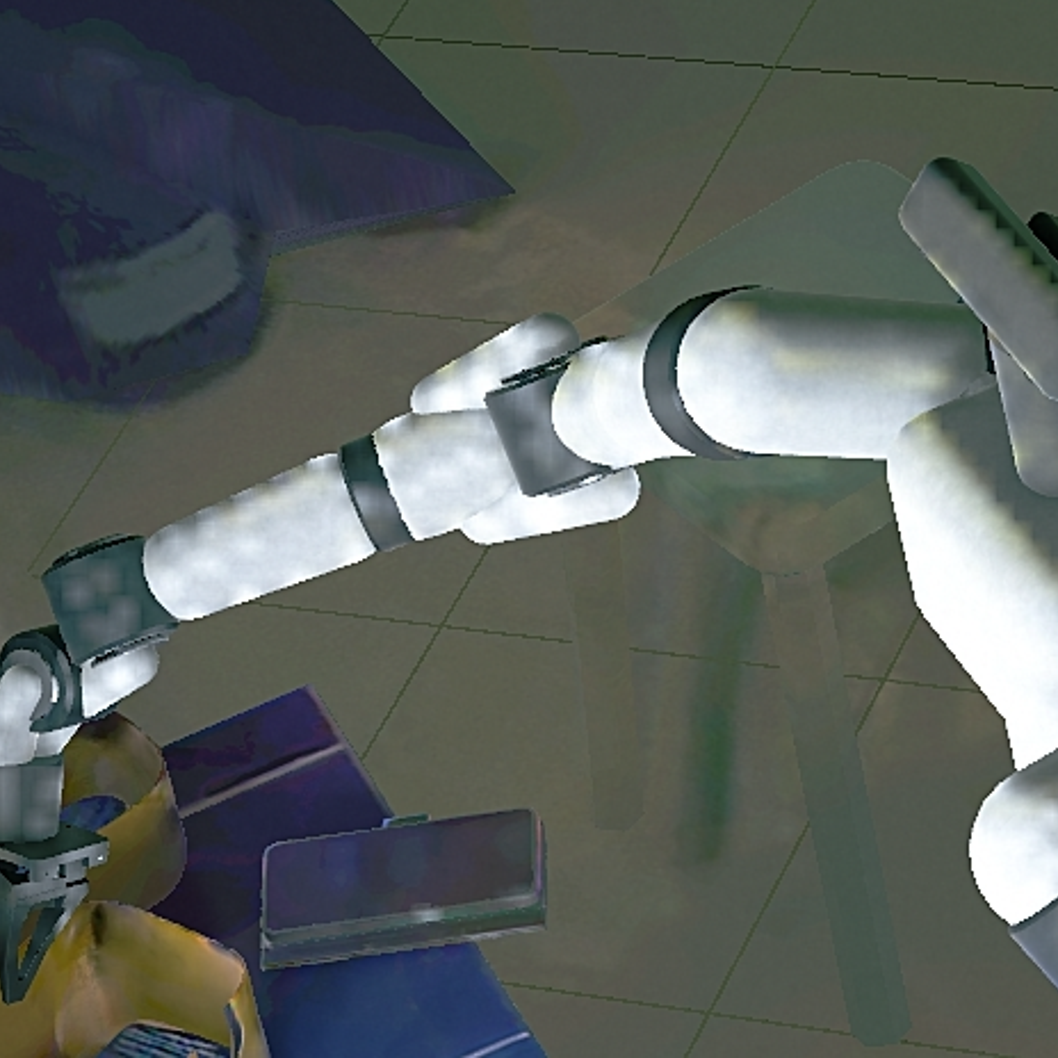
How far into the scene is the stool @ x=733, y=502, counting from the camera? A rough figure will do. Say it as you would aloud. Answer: Four hundred seventy centimetres
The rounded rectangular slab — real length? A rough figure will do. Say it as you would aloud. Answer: Seventeen centimetres
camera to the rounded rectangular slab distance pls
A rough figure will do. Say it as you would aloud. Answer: Four hundred centimetres
